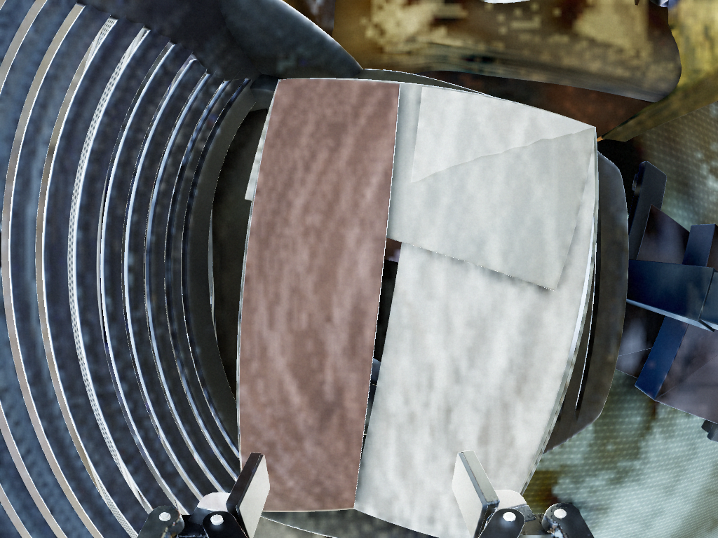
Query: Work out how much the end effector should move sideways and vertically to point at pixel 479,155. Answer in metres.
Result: Right: 0.066 metres / up: 0.155 metres.
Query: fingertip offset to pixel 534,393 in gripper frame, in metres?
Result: Right: 0.108 metres / up: 0.013 metres / forward: 0.034 metres.
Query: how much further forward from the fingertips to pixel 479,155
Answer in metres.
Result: Approx. 0.038 metres.
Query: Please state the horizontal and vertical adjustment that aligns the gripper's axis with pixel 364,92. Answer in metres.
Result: Right: 0.002 metres / up: 0.197 metres.
